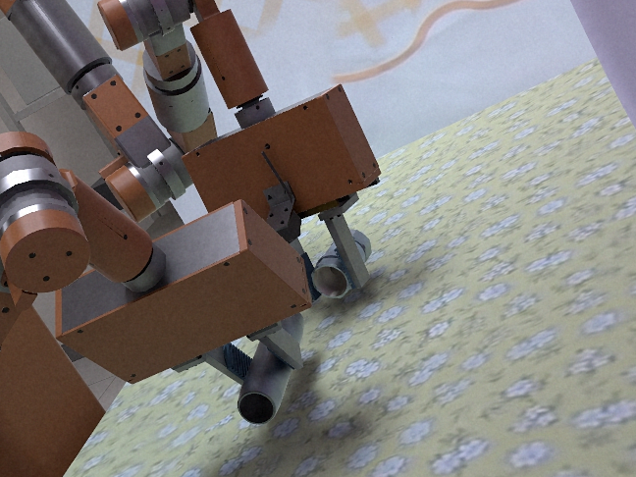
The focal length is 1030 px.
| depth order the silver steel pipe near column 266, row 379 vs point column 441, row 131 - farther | point column 441, row 131 |
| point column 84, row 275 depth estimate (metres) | 0.722 |
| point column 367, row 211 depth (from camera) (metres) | 1.177 |
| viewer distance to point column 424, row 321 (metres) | 0.843 |
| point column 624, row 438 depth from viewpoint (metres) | 0.577 |
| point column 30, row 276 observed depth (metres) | 0.545 |
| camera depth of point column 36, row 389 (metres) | 1.016 |
